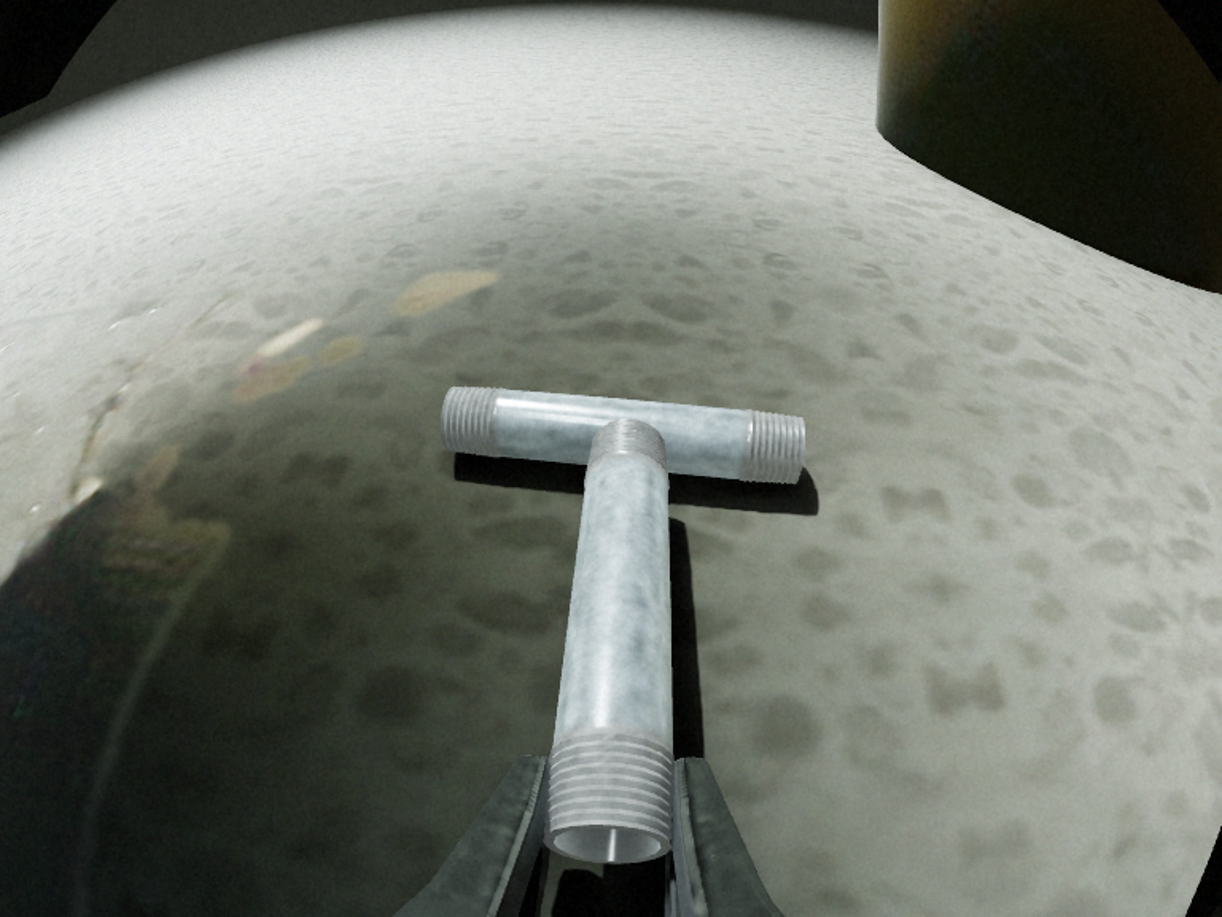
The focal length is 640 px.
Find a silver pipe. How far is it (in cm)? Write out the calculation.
Position in the image: (715, 443)
Endpoints: (440, 415), (804, 451)
Size in pixels = √((804 − 440)² + (451 − 415)²) = 366 px
Physical size ≈ 9.9 cm
Depth = focal length × physical size ÷ size in pixels = 640 × 9.9 ÷ 366 = 17.3 cm
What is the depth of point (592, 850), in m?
0.09
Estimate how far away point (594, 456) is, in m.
0.15
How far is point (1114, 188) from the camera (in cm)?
29.6
